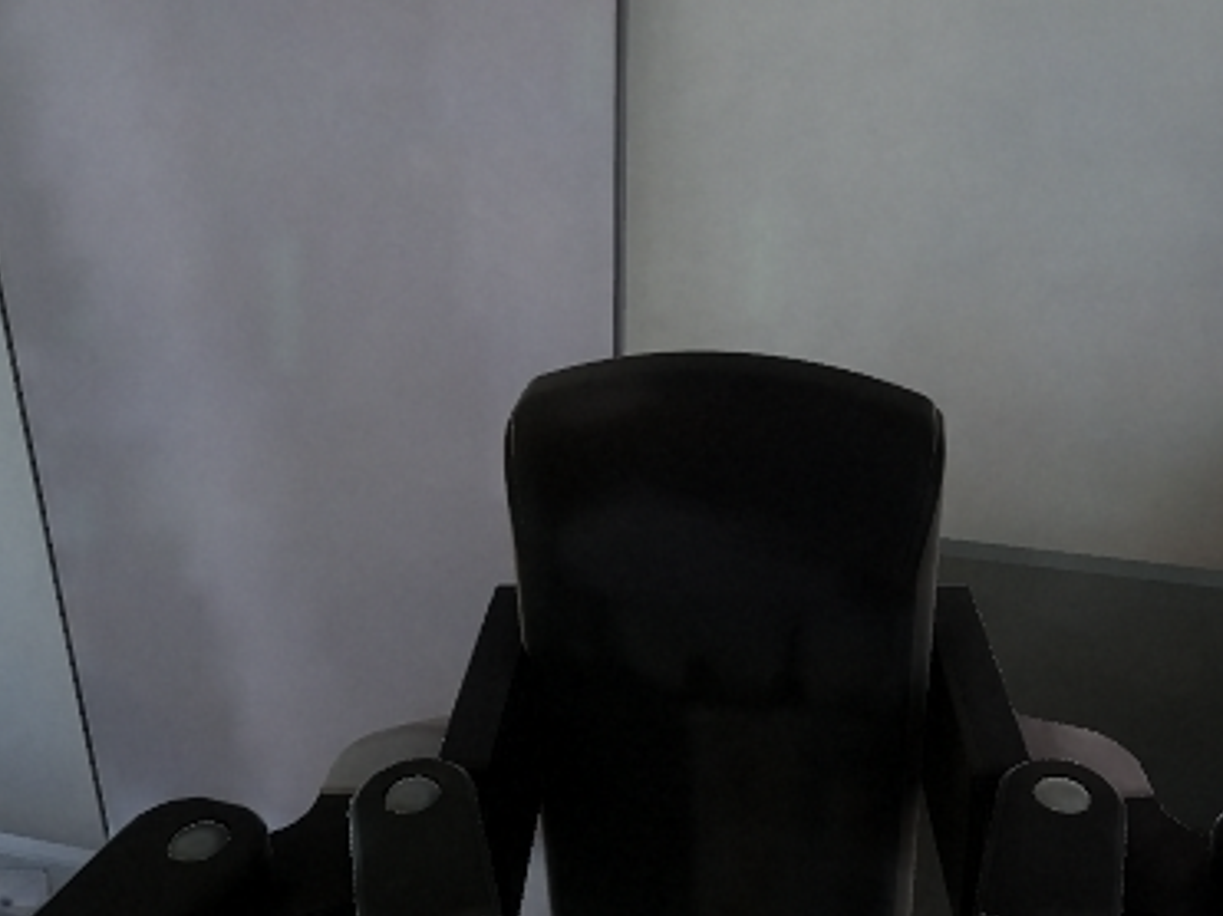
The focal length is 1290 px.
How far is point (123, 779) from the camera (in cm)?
81.3
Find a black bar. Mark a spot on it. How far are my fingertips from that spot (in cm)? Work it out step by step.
Where the fingertips would meet: pixel (731, 642), depth ≈ 17.0 cm
Black bar: pixel (664, 719), depth ≈ 14.8 cm
Ahead = object depth - fingertip depth = 14.8 - 17.0 = -2.2 cm
Right of the fingertips ≈ -0.8 cm
Down from the fingertips ≈ 0.3 cm
Distance = √(ahead² + right² + down²) = √((-2.2)² + (-0.8)² + 0.3²) = 2.4 cm
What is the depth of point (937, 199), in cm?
63.2
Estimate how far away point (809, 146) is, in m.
0.632
